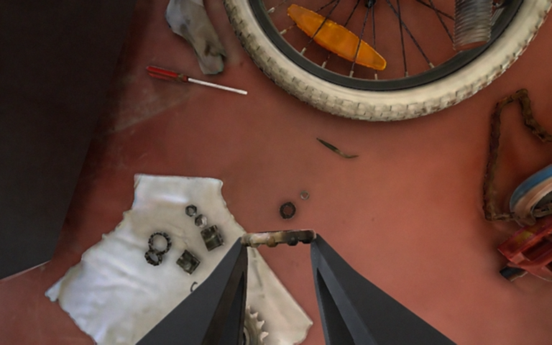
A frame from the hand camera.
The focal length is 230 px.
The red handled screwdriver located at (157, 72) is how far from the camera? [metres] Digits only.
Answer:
0.299
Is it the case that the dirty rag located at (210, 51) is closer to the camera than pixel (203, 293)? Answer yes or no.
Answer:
No
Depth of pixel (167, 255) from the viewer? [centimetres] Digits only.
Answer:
31.5
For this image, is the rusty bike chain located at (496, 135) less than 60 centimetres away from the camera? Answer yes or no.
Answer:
Yes
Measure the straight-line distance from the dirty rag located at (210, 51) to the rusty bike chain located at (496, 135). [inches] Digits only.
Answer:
14.6
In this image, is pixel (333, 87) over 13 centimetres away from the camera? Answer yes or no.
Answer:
Yes
